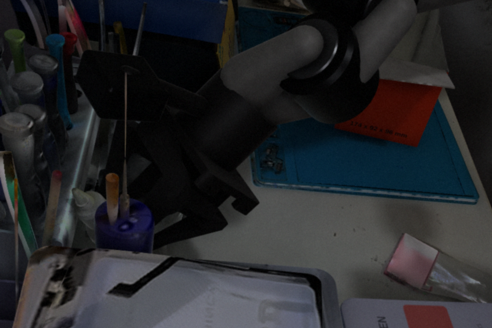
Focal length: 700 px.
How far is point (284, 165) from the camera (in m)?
0.684
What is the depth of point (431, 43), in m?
0.762
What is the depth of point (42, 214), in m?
0.443
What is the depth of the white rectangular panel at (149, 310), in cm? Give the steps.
Real size ≈ 15.5 cm
Edges: (50, 306), (322, 317)
Apparent size = √((322 − 50)² + (317 − 306)²) = 272 px
Distance = focal length × real size ÷ apparent size = 700 × 15.5 ÷ 272 = 39.9 cm
